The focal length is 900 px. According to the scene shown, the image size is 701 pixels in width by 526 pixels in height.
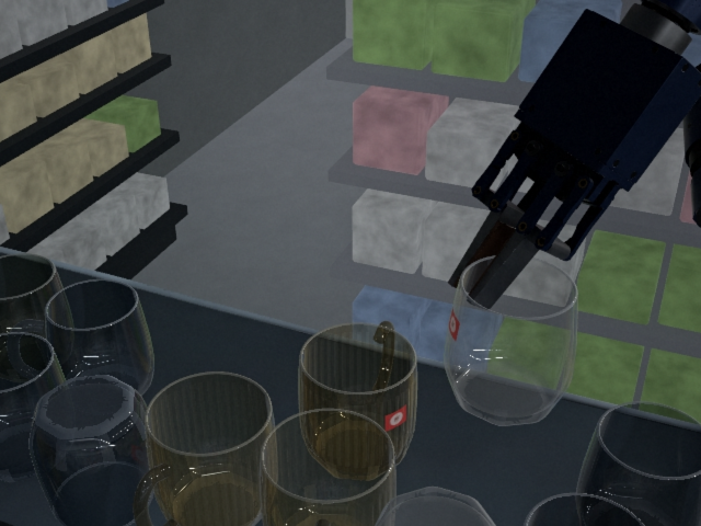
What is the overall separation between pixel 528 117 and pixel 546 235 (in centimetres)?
8.1

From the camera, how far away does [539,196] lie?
0.571m

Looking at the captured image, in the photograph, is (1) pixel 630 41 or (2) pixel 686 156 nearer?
(1) pixel 630 41

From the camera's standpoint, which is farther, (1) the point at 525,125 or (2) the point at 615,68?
(1) the point at 525,125

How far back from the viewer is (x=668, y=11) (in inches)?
21.34

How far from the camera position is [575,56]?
0.573 m

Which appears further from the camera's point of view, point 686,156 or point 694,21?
point 686,156

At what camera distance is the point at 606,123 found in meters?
0.546

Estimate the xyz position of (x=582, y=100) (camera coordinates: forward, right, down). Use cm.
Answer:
(56.2, 14.4, -10.1)

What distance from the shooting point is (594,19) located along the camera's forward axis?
0.570 metres

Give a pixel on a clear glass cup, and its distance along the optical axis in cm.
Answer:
[527, 347], 55.5 cm

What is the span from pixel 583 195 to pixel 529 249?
0.055m

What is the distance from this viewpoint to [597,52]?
1.845ft

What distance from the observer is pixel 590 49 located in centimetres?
56.6

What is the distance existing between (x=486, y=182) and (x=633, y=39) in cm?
12.6

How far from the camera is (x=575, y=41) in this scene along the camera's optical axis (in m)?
0.575

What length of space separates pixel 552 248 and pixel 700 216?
317 mm

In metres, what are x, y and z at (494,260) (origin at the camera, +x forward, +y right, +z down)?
(0.590, 0.094, -0.002)
